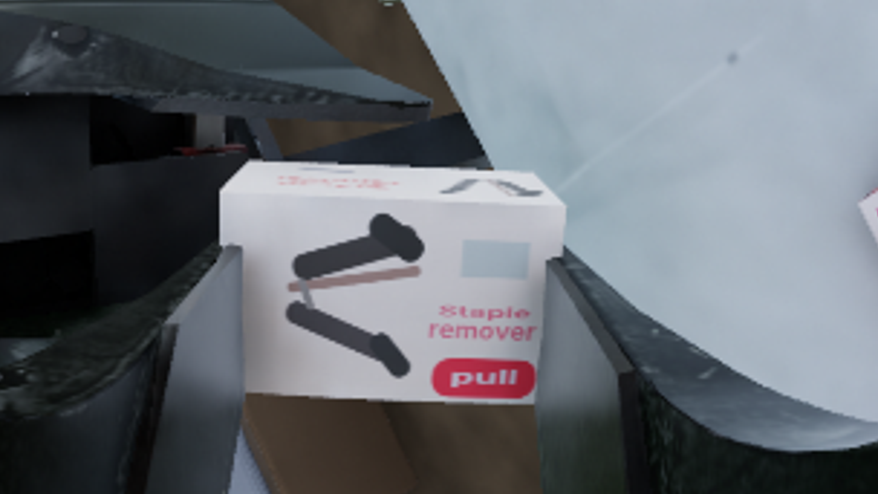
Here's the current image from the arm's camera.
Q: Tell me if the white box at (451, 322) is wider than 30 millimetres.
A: yes
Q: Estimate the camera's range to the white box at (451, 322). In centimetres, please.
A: The range from the camera to the white box at (451, 322) is 13.4 centimetres.
